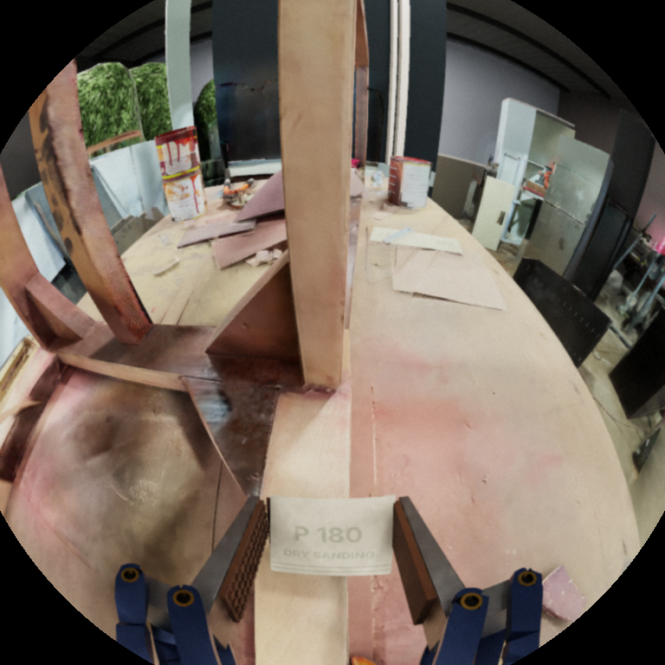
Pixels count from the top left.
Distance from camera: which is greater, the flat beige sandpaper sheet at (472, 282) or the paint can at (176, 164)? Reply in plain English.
For the flat beige sandpaper sheet at (472, 282) versus the paint can at (176, 164), the deeper object is the paint can.
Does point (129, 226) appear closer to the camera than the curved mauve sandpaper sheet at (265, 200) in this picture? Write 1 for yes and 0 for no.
0
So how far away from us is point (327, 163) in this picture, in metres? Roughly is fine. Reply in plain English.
Seen from the camera, point (327, 163) lies at a depth of 0.09 m.
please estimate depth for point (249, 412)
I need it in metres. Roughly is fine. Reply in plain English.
Point (249, 412) is at a depth of 0.17 m.
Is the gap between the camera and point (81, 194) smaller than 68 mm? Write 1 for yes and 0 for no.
0
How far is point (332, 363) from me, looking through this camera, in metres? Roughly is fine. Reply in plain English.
Looking through the camera, point (332, 363) is about 0.17 m away.
